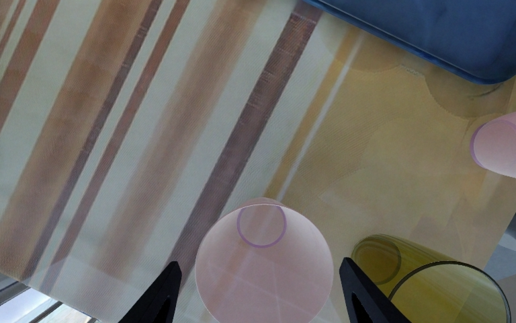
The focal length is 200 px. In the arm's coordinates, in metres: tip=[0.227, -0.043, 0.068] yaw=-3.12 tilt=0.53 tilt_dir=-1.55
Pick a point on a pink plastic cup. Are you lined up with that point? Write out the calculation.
Pink plastic cup: at (273, 286)
Where the gripper would land: (259, 222)
Offset right in the image ≈ 0.009 m
Offset up in the image ≈ -0.031 m
Image right, in the arm's axes = (cos(yaw), sin(yaw)) = (cos(-3.12), sin(-3.12)) = (-1.000, -0.022)
Image up, in the arm's axes = (-sin(yaw), cos(yaw)) = (0.022, -1.000)
Move = offset right × image right + offset up × image up = 0.009 × (-1.000, -0.022) + (-0.031) × (0.022, -1.000) = (-0.010, 0.031) m
Goal = tip + move = (0.227, -0.043) + (-0.010, 0.031) = (0.217, -0.012) m
Length of the move = √((-0.010)² + 0.031²) = 0.033 m
Lined up (within 0.02 m)? 0.033 ≥ 0.02, so no
